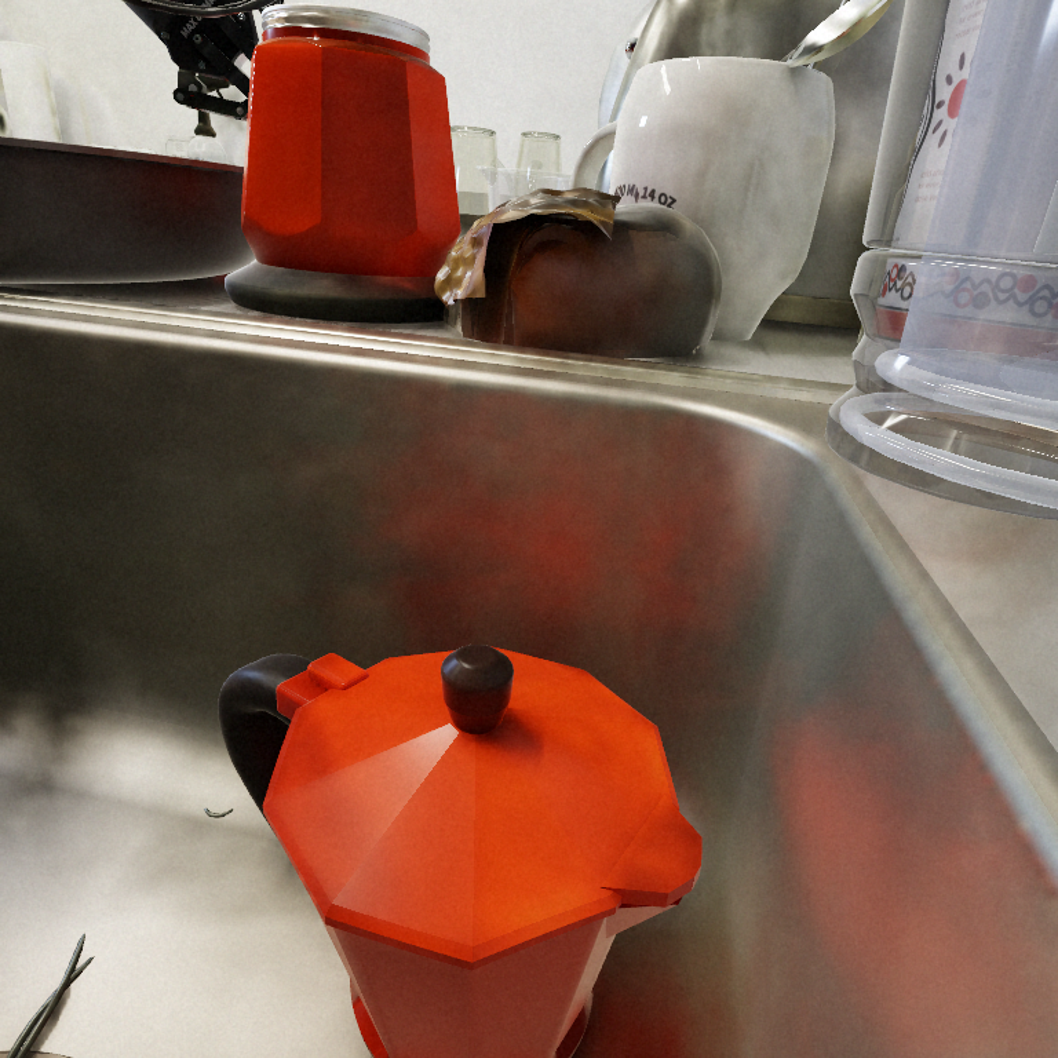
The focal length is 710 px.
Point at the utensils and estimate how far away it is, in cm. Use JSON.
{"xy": [858, 11], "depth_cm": 27.5}
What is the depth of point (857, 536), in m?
0.136
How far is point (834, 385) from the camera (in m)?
0.239
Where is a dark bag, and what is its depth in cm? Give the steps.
Location: (599, 250)
Edges: (446, 254), (721, 286)
Apparent span = sqrt((721 - 446)^2 + (286 - 254)^2) = 277 px
Actual span ≈ 11.0 cm
Distance from the camera = focal length * actual span / apparent span = 710 * 11.0 / 277 = 28.2 cm
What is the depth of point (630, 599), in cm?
24.9
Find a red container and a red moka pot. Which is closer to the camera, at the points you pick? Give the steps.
Red container: at (371, 126), depth ≈ 28.6 cm
Red moka pot: at (484, 879), depth ≈ 15.3 cm
Comparison: 15.3 < 28.6
Closer: red moka pot
